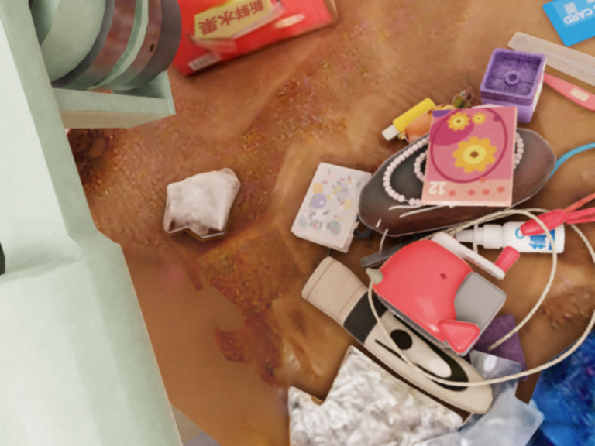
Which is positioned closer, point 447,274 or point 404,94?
point 447,274

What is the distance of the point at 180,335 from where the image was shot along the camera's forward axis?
1.911 feet

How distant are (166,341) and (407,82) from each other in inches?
14.02

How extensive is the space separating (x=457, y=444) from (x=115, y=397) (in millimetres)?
345

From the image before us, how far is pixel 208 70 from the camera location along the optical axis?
0.689 m

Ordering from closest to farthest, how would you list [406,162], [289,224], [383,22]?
[406,162], [289,224], [383,22]

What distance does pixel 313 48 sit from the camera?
25.65 inches

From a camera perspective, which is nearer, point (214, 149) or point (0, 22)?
point (0, 22)

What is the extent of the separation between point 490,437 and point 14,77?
1.324ft

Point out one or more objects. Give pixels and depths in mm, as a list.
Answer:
- beige cord (498, 215): 503 mm
- white crumpled tissue (196, 209): 602 mm
- purple square container (505, 82): 524 mm
- red crank pencil sharpener (451, 289): 443 mm
- pink flowered square (467, 179): 466 mm

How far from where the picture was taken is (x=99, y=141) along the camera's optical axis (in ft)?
2.319

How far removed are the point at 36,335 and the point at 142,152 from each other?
0.539 meters

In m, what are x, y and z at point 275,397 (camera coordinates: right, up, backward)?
(-0.020, -0.158, -0.531)

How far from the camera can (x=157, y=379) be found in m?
0.195

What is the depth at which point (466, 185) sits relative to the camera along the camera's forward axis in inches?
18.26

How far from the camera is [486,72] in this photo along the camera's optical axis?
523 millimetres

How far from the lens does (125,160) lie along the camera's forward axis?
68.3 cm

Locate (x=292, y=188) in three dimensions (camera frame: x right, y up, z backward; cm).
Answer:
(-0.5, 3.5, -59.9)
